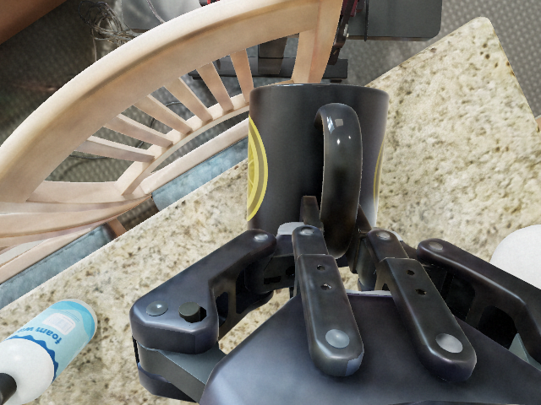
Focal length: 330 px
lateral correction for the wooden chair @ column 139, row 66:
17 centimetres left
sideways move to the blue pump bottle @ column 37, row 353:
26 centimetres left
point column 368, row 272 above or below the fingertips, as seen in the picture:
below
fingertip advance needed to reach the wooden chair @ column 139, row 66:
21 centimetres
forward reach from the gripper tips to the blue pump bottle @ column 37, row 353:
8 centimetres
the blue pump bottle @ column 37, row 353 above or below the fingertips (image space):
below
